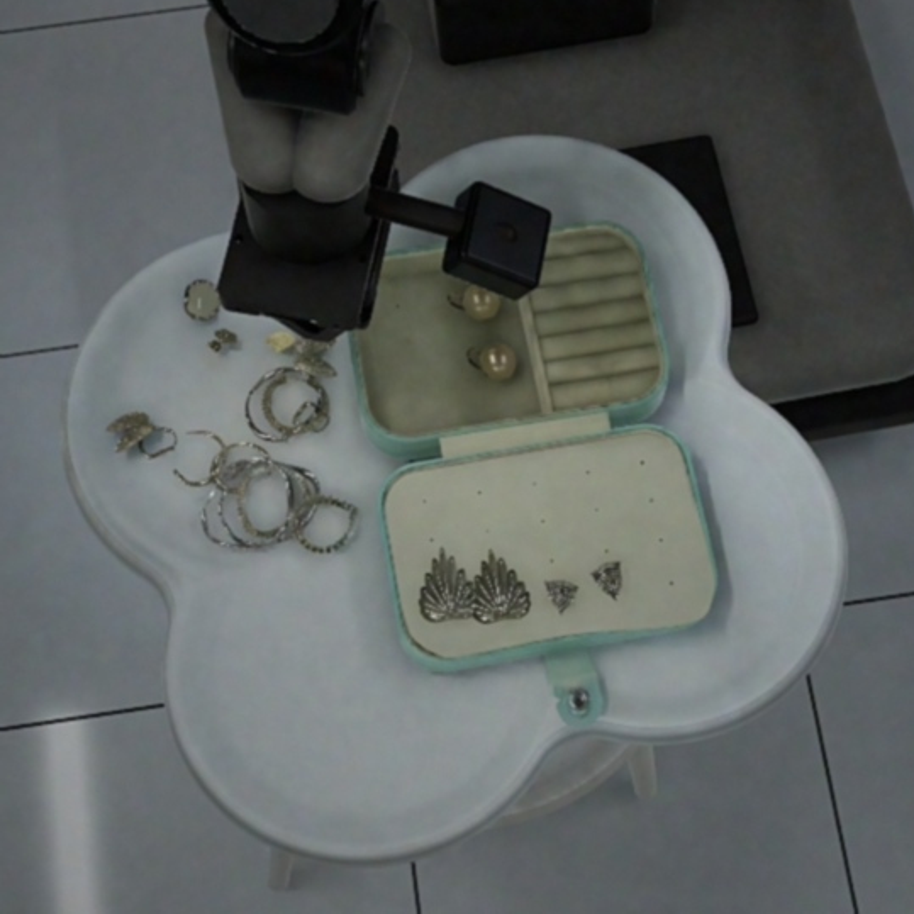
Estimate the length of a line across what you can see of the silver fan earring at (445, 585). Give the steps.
Real size ≈ 3.8 cm
Edge pixels: (441, 546), (449, 620)
Size in pixels = √((449 − 441)² + (620 − 546)²) = 74 px
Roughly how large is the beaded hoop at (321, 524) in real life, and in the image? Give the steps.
Real size ≈ 3.1 cm
Edge pixels: (293, 517), (354, 532)
Size in pixels = √((354 − 293)² + (532 − 517)²) = 63 px
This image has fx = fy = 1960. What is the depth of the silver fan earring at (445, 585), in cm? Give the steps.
Depth = focal length × real size ÷ size in pixels = 1960 × 3.8 ÷ 74 = 100.6 cm
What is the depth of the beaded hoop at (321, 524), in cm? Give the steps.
Depth = focal length × real size ÷ size in pixels = 1960 × 3.1 ÷ 63 = 96.4 cm
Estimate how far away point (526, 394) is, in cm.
102.0
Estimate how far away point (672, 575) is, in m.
0.965
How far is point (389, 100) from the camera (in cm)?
82.2
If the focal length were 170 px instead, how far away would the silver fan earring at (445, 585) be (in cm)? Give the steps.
Depth = focal length × real size ÷ size in pixels = 170 × 3.8 ÷ 74 = 8.7 cm
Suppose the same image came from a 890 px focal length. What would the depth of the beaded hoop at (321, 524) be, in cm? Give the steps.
Depth = focal length × real size ÷ size in pixels = 890 × 3.1 ÷ 63 = 43.8 cm
